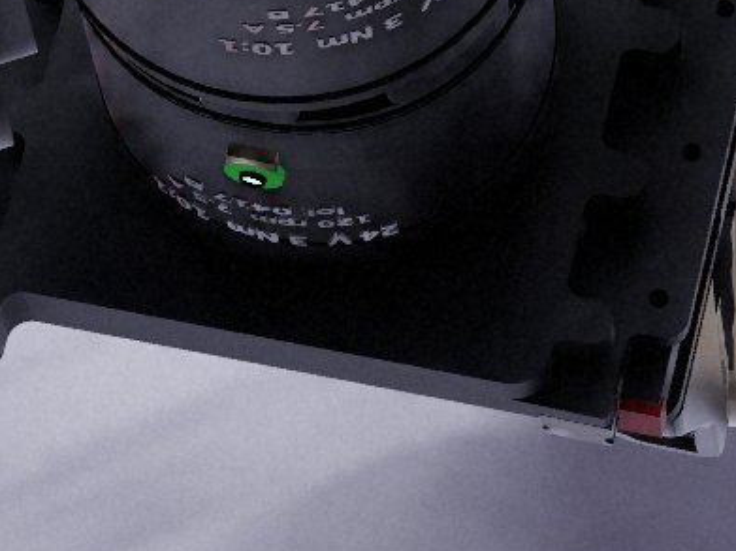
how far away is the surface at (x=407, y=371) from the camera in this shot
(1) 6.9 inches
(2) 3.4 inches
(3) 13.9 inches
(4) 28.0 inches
4
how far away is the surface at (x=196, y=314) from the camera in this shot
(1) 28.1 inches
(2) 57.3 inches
1
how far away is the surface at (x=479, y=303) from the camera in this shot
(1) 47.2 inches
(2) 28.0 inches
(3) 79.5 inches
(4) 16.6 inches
2
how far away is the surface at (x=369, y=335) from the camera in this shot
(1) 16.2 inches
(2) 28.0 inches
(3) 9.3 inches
2
